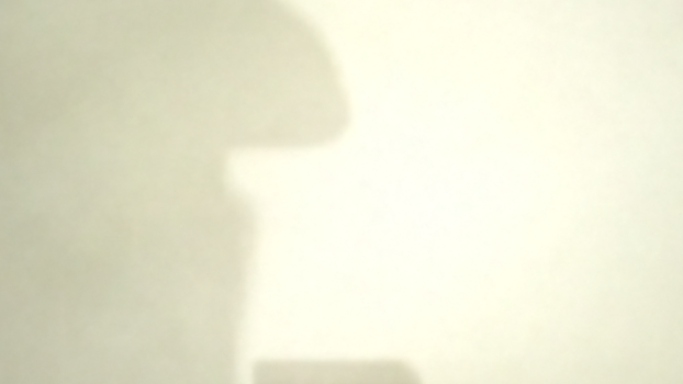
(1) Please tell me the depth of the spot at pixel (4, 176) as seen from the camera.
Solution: Approximately 11.4 cm.
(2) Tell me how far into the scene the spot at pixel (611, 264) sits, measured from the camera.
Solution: Approximately 11.8 cm.
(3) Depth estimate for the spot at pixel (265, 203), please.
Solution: Approximately 11.6 cm.
